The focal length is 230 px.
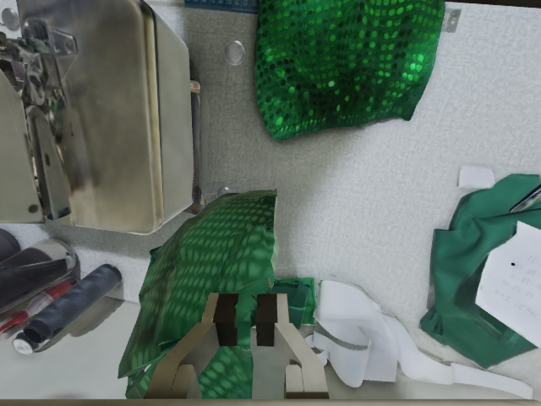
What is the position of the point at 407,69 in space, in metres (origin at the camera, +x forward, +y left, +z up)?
(0.252, -0.149, 0.145)

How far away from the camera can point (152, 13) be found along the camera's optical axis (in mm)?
194

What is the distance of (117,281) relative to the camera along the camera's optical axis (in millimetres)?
413

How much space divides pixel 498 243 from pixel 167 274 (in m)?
0.369

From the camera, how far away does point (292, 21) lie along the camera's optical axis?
0.249 m

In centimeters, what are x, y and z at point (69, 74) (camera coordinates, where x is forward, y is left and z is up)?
(20.9, 18.2, 11.7)

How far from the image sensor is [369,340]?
33.8 cm

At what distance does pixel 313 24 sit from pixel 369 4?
5.9 cm

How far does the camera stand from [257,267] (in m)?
0.128

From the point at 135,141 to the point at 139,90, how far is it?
4.6 centimetres

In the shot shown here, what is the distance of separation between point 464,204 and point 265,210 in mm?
273

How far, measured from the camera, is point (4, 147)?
0.169 meters

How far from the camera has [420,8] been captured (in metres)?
0.231

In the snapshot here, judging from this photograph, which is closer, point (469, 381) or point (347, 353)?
point (347, 353)

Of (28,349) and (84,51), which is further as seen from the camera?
(28,349)

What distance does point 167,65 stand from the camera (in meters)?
0.219

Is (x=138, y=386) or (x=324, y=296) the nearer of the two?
(x=138, y=386)
